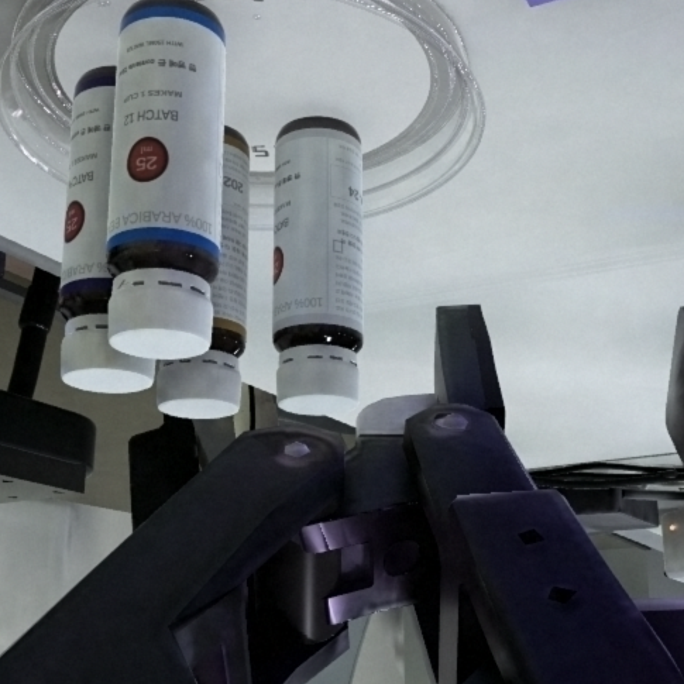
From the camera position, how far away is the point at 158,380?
0.28 meters

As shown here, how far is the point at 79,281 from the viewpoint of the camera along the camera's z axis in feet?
0.82

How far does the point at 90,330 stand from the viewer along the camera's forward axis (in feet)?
0.81

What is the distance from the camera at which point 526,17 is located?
0.25 m

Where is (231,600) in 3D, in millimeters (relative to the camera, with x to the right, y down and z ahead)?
(-11, 25, 102)

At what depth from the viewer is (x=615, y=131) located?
303mm

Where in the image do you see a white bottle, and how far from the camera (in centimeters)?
(169, 150), 22.9 centimeters

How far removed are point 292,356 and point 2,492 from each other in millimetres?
288

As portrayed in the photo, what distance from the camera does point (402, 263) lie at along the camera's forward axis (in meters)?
0.40

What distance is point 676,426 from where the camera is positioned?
16.2cm

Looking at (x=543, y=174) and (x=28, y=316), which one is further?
(x=28, y=316)

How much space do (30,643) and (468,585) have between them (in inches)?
1.53

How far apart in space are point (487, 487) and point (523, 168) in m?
0.23

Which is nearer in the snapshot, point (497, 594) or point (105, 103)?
point (497, 594)

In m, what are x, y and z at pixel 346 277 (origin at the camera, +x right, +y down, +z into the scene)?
(0.001, -0.017, 0.277)

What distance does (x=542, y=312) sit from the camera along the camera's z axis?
0.45m
